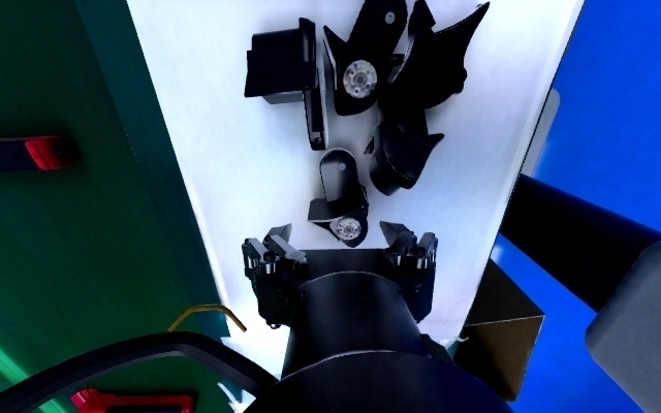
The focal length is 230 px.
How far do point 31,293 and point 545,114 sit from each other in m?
1.26

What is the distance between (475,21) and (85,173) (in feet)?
1.48

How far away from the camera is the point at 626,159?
104.4 cm

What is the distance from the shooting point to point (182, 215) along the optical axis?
30.5cm

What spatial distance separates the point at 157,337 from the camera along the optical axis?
56 mm

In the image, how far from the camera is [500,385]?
2.696 ft

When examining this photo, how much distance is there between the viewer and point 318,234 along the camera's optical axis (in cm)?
31.6

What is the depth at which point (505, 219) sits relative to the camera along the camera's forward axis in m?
0.46

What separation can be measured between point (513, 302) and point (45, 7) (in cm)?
99.9

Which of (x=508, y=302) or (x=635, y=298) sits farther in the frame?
(x=508, y=302)

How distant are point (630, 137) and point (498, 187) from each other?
132.7cm

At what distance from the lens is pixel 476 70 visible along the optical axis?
0.761 ft

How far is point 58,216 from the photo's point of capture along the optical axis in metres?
0.32

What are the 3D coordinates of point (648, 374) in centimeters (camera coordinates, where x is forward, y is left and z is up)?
(24.3, -33.2, -17.6)

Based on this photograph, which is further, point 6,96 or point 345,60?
point 6,96

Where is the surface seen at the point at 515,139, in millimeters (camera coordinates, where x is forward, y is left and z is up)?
(262, -209, 75)

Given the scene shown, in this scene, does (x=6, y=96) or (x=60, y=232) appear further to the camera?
(x=60, y=232)
